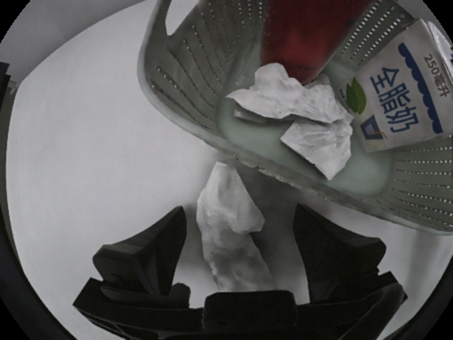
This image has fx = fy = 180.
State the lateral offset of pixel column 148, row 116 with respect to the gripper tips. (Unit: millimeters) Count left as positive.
81
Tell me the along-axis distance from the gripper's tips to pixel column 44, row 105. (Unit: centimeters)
6.0
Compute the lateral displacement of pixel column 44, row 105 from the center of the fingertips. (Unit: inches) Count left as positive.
11.2
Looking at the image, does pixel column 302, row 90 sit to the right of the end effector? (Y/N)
Y
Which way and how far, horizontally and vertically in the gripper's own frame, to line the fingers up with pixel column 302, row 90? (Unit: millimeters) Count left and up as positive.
[-42, 89]
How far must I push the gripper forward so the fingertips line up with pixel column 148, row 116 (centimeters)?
4.0
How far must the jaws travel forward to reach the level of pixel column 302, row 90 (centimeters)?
1.4
